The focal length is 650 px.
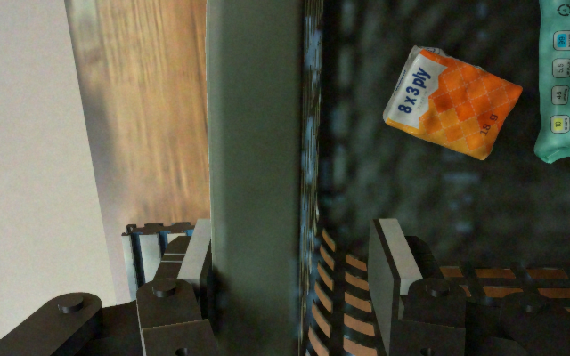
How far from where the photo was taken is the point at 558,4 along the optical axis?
39.8 centimetres

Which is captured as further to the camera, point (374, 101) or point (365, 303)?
point (365, 303)

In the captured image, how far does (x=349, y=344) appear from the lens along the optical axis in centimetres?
54.0

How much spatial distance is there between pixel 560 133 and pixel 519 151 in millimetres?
43

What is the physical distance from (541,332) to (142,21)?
383 mm

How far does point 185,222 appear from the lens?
0.502m

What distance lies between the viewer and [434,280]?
0.463 ft

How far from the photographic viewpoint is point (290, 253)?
15.6 centimetres

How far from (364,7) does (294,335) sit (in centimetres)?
29.9

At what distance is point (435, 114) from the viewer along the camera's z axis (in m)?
0.415

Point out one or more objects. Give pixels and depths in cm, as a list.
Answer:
- orange tissue pack (453,109): 41.5 cm

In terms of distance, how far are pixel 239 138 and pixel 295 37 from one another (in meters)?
0.025

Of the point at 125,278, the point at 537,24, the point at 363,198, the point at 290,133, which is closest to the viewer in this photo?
the point at 290,133

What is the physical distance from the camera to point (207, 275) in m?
0.150

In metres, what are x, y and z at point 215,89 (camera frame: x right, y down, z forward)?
(-0.015, -0.019, 0.139)

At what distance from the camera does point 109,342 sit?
5.24 inches

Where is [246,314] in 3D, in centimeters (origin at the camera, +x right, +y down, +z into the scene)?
(-0.9, 3.3, 15.9)

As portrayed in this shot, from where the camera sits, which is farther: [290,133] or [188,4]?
[188,4]
